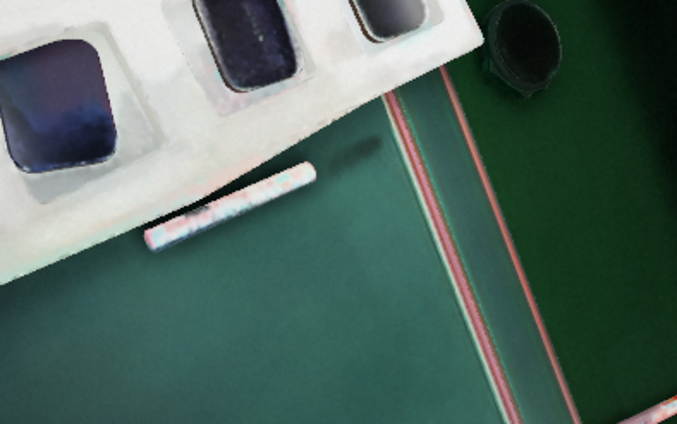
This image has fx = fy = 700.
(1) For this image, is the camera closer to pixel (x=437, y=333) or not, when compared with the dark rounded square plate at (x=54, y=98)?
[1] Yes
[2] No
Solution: [2] No
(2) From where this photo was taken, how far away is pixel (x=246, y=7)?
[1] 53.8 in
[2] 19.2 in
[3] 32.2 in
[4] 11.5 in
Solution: [4] 11.5 in
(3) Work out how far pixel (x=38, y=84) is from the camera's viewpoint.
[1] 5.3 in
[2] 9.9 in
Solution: [2] 9.9 in
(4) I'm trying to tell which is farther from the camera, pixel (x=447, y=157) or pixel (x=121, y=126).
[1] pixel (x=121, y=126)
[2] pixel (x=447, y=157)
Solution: [2] pixel (x=447, y=157)
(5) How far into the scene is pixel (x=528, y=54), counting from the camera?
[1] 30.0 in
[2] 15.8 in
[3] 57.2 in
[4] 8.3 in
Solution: [2] 15.8 in
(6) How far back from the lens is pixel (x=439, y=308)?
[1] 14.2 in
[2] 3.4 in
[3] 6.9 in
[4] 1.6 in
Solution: [1] 14.2 in
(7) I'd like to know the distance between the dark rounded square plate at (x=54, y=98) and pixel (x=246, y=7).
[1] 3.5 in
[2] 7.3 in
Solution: [1] 3.5 in
